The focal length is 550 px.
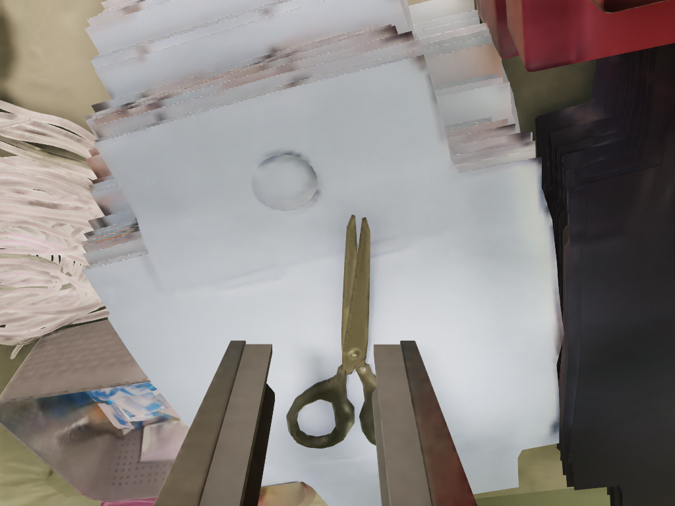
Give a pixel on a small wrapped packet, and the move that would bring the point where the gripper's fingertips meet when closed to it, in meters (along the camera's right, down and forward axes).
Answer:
(133, 408), offset (-0.152, 0.084, 0.266)

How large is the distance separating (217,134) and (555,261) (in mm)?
147

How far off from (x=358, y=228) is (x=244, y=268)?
51 mm

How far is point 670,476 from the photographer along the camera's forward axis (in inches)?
13.73

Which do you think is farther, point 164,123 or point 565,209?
point 565,209

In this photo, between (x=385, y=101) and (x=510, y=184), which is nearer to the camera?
(x=385, y=101)

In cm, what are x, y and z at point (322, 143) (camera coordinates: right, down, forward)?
(-0.5, -3.9, 20.0)

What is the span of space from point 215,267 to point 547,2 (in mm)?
153

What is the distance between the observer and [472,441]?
1.048ft

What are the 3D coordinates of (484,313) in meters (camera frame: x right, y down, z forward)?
(0.067, 0.027, 0.252)

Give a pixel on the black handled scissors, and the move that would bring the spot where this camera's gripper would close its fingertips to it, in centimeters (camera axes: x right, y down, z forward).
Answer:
[326, 392], offset (-0.1, 3.3, 11.0)

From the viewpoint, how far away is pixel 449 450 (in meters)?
0.116

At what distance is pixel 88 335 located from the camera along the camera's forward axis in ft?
1.215

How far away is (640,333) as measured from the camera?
0.871 ft

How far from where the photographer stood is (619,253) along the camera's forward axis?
0.236 meters

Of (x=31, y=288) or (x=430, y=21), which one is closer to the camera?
(x=430, y=21)

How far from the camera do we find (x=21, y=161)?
0.296 meters

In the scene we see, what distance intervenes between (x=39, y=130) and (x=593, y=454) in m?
0.360

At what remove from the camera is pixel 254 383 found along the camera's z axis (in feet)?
0.455
